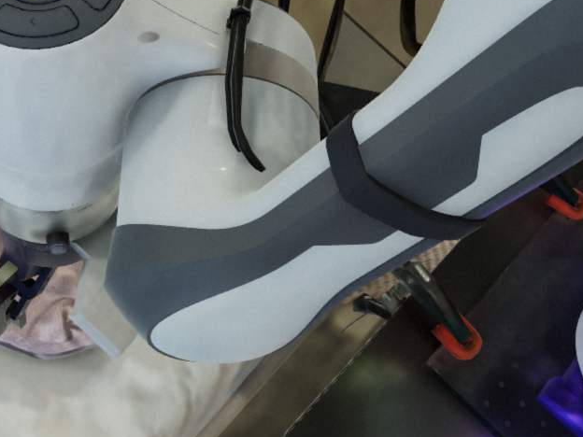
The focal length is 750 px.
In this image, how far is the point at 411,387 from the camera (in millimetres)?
706

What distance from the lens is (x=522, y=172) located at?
25.0cm

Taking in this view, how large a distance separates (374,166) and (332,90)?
24.40 inches

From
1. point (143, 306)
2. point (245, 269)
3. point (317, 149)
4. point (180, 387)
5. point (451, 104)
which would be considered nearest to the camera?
point (451, 104)

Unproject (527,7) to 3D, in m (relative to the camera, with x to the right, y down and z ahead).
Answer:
(0.065, -0.058, 0.211)

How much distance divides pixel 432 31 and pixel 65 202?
22.4 centimetres

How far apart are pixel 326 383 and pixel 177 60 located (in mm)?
1219

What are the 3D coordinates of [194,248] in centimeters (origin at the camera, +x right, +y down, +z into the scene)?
(-3.8, 1.2, 28.9)

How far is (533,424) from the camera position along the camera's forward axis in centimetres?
70.8

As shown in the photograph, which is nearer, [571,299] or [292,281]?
[292,281]

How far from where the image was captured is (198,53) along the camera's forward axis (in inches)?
12.74

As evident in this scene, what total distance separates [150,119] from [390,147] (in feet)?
0.438

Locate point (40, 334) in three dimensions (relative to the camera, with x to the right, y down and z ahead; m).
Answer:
(-0.227, 0.106, 0.665)

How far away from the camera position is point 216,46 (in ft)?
1.072

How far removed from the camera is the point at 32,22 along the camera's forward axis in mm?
280

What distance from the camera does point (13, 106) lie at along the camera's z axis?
0.996 ft

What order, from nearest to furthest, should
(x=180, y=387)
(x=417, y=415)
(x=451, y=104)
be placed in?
(x=451, y=104) < (x=417, y=415) < (x=180, y=387)

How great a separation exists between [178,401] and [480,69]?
58.9 cm

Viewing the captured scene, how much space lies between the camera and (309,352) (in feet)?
4.887

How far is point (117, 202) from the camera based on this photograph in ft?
1.440

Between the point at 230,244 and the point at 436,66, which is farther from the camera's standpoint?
the point at 230,244

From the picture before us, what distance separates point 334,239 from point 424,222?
32 millimetres

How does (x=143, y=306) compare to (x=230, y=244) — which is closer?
(x=230, y=244)
